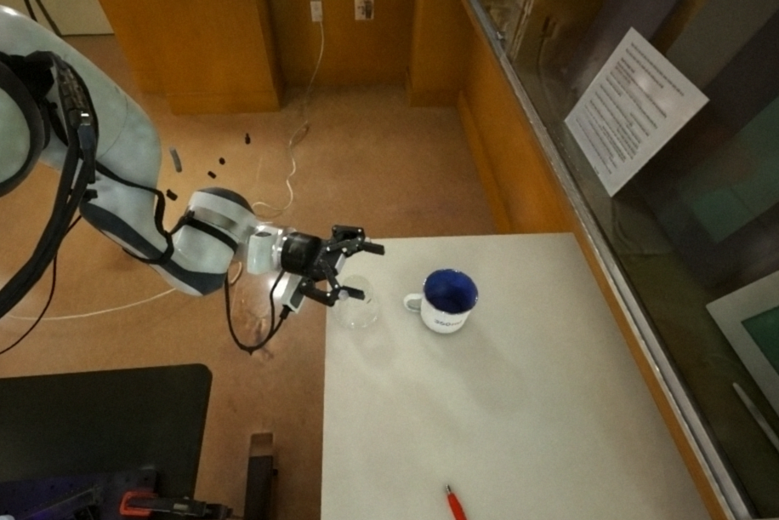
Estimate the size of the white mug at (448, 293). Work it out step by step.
Physical size ≈ 11.8 cm
Endpoints: (424, 321), (465, 274)
Size in the image = √((465 − 424)² + (321 − 274)²) = 62 px
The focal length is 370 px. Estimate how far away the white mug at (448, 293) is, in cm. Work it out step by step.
Depth = focal length × physical size / size in the image = 370 × 11.8 / 62 = 70.4 cm
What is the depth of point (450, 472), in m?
0.580
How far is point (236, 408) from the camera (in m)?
1.402
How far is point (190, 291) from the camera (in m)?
0.587
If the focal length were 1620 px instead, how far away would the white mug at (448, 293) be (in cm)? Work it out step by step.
Depth = focal length × physical size / size in the image = 1620 × 11.8 / 62 = 308.3 cm
